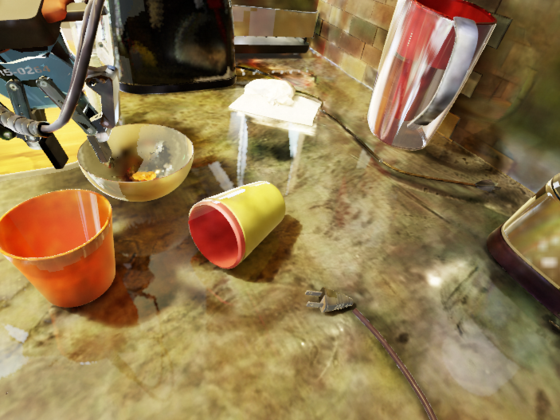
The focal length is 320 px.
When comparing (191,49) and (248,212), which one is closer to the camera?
(248,212)

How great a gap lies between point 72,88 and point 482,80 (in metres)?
0.659

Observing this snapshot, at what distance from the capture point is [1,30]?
0.668 ft

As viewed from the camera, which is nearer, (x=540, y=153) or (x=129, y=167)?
(x=129, y=167)

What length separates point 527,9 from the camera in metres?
0.463

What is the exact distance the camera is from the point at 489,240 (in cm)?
42.6

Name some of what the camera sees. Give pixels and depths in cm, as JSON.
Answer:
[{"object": "pitcher", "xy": [420, 21], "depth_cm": 43.7}, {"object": "power cable", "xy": [432, 419], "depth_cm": 26.9}, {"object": "long rectangular container", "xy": [304, 4], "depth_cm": 79.7}, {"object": "plastic container", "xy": [71, 252], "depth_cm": 25.4}]

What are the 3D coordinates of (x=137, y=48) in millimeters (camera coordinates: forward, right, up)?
(551, -242, 282)

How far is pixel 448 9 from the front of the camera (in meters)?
0.544

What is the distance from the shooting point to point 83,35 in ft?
0.573

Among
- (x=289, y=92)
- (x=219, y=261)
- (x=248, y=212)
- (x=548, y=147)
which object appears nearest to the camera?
(x=248, y=212)

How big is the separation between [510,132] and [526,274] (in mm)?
306

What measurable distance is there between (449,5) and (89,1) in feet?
2.020

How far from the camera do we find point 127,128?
1.397ft

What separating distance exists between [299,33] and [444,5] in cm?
40.1

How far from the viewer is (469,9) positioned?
508 millimetres

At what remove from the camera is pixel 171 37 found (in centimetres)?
56.3

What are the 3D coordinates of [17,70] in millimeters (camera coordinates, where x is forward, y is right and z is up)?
(301, -233, 128)
